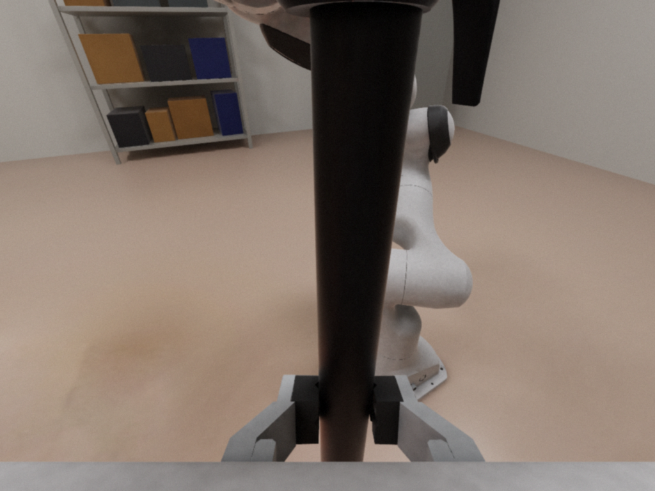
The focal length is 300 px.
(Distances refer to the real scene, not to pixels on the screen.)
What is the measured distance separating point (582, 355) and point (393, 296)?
0.671 meters

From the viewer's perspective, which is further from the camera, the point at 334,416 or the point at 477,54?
the point at 334,416

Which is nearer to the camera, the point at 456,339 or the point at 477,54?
the point at 477,54

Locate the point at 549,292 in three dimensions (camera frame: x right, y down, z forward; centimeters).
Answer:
(77.1, 16.3, 104.8)

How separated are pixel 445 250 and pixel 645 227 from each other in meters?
1.478

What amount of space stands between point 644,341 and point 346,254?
124.3cm

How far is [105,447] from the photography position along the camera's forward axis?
66.8cm

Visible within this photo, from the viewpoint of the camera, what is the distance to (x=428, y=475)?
0.069 metres

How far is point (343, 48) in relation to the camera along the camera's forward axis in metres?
0.050

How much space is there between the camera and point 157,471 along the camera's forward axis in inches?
2.76

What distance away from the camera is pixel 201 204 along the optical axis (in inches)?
66.23

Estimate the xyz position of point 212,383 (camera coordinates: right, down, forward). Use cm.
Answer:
(-30.0, 36.0, 79.0)

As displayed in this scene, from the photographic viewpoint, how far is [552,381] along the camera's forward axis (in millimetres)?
776

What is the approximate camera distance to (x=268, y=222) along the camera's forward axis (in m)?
1.503

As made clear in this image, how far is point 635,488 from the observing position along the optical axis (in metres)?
0.065

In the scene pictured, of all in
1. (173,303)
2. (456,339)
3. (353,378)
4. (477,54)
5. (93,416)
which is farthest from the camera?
(173,303)

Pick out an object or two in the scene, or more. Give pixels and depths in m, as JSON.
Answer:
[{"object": "black stand", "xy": [361, 92], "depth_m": 0.053}]

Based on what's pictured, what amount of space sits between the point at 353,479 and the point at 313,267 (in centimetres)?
112.6
